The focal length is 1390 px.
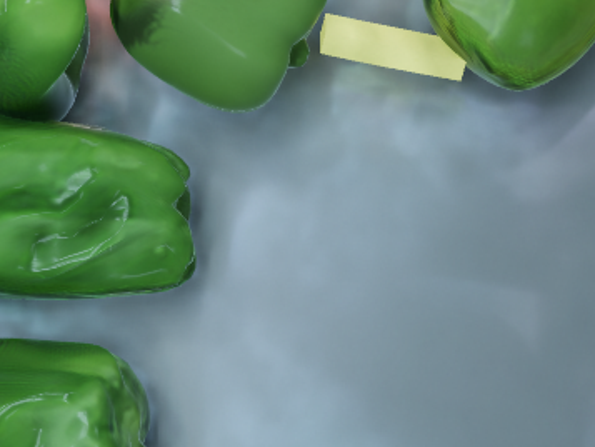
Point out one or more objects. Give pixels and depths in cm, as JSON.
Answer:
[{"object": "green bell pepper", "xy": [229, 19], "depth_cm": 54.3}]

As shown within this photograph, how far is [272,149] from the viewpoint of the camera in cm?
61.8

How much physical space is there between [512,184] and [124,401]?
0.20 m

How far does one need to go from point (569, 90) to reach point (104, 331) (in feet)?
0.77

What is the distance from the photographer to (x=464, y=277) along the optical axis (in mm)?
621

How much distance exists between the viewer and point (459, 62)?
0.60 metres

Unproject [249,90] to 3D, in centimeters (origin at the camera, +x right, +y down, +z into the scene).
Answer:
(-1.9, -5.3, 55.6)

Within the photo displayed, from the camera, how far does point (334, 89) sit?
2.046ft

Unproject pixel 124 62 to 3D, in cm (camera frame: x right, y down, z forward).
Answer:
(-7.7, -7.2, 61.4)

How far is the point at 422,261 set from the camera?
620 millimetres

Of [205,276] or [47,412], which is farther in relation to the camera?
[205,276]

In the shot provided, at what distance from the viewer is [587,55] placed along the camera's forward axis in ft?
2.09

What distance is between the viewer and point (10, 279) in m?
0.55

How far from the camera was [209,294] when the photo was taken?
0.61m

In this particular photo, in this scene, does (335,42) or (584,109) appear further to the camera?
(584,109)

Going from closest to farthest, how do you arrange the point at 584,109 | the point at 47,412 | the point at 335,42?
the point at 47,412, the point at 335,42, the point at 584,109

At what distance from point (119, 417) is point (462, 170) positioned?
191 millimetres

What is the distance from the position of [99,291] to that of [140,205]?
0.130ft
